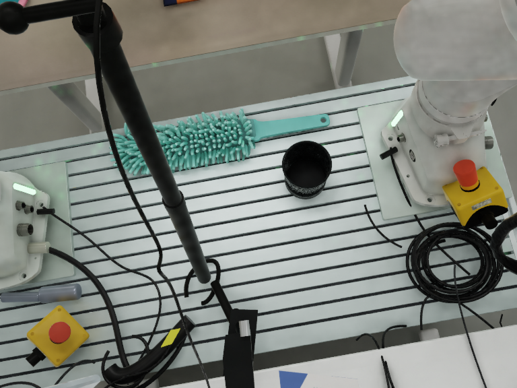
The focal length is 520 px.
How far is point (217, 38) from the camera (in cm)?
92.0
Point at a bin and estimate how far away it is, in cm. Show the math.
Pixel: (309, 159)
Opposite edges: (282, 170), (331, 170)
Span in the image = 331 - 282 = 49 px
Real span ≈ 8.4 cm
Depth = focal length · real span / span in the image = 520 · 8.4 / 49 = 89.1 cm
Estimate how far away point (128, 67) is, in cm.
38.0
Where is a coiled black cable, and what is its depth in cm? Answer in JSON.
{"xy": [474, 286], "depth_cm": 88.4}
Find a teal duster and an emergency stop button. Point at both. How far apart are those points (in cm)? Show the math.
Teal duster: at (207, 145), depth ≈ 96.7 cm
Emergency stop button: at (59, 338), depth ≈ 84.1 cm
Difference in the image plane ≈ 39.8 cm
Depth difference = 96.7 - 84.1 = 12.6 cm
Distance = √(difference in the image plane² + depth difference²) = √(39.8² + 12.6²) = 41.7 cm
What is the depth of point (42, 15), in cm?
31.5
